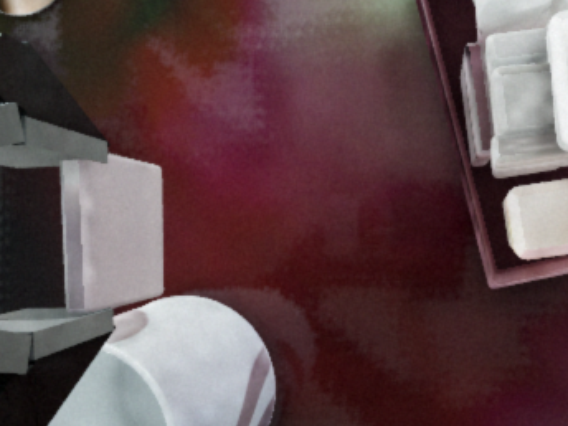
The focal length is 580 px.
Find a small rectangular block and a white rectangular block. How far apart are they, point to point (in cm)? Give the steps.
Small rectangular block: pixel (109, 263), depth ≈ 15.9 cm
White rectangular block: pixel (509, 89), depth ≈ 18.8 cm
Difference across the image ≈ 13.2 cm
Depth difference = 18.8 - 15.9 = 2.9 cm
Distance = sqrt(difference across the image^2 + depth difference^2) = sqrt(13.2^2 + 2.9^2) = 13.5 cm
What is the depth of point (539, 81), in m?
0.190
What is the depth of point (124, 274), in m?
0.168
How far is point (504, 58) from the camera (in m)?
0.191
